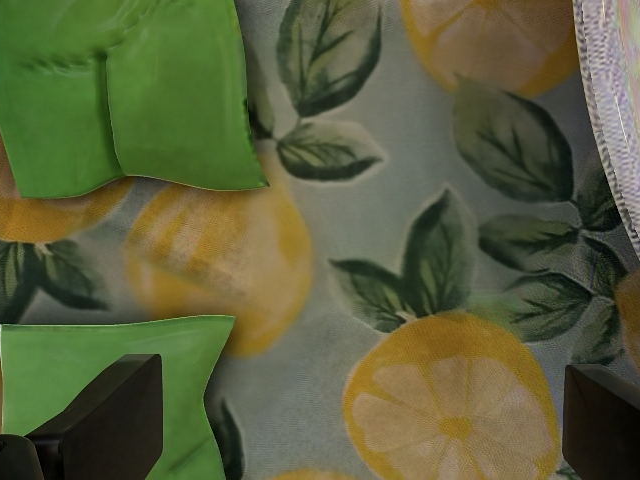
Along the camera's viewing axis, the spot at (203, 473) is 0.180 meters out.
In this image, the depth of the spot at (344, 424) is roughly 0.187 meters.
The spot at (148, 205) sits 0.183 meters from the camera.
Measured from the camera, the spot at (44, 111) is 0.163 meters away.
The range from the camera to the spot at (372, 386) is 0.183 meters.
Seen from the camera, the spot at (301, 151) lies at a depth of 0.179 meters.
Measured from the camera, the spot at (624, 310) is 0.179 meters away.
